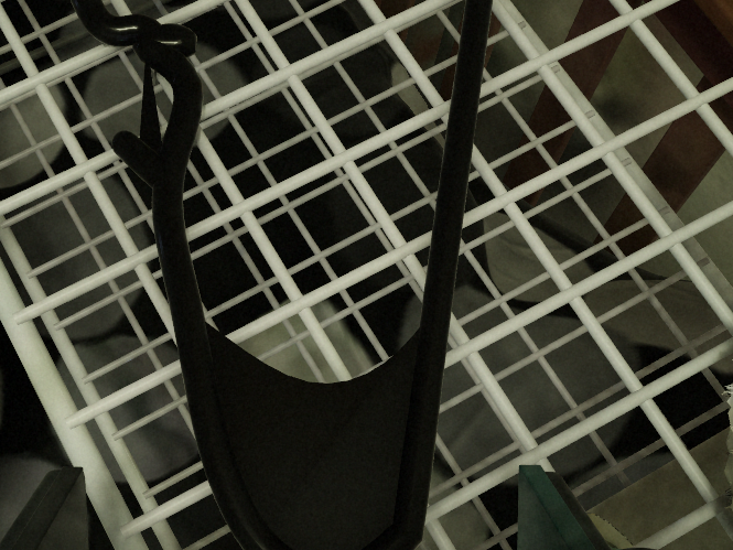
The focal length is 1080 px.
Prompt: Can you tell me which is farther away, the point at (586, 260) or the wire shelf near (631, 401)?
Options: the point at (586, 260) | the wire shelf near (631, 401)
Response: the point at (586, 260)

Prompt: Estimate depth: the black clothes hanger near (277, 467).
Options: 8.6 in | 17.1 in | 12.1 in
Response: 8.6 in

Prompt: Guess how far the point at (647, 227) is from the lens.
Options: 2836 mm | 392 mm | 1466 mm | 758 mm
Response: 758 mm

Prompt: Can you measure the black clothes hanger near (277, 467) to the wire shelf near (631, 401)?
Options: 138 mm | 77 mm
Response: 77 mm

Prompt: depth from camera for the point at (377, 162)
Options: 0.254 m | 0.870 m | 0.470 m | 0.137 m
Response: 0.470 m

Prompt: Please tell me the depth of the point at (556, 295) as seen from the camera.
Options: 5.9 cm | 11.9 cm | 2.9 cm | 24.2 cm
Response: 24.2 cm

